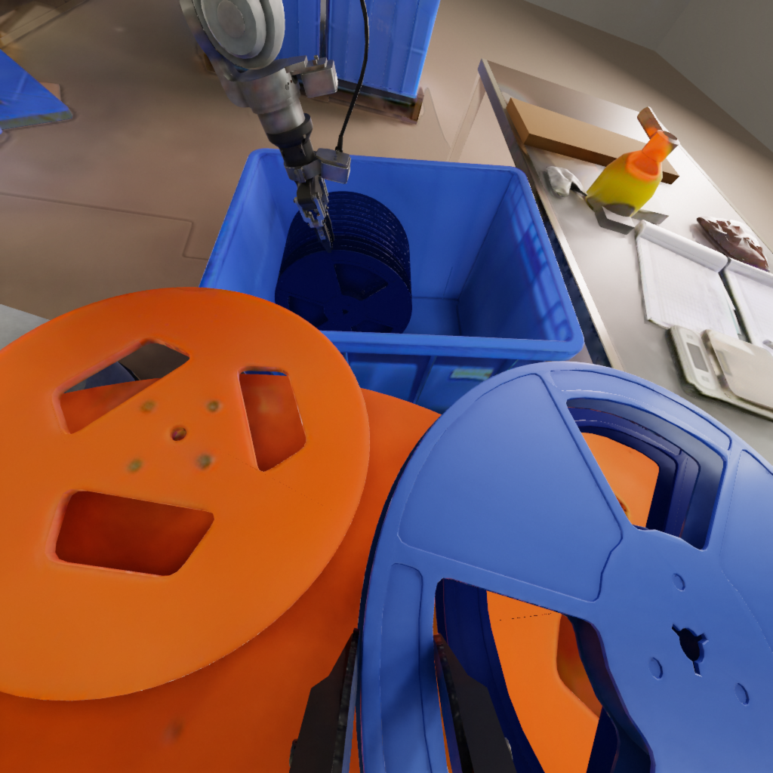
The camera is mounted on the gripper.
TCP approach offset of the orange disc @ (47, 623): 0.027 metres
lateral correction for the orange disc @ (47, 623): left
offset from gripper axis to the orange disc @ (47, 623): 0.185 metres to the left, 0.013 metres down
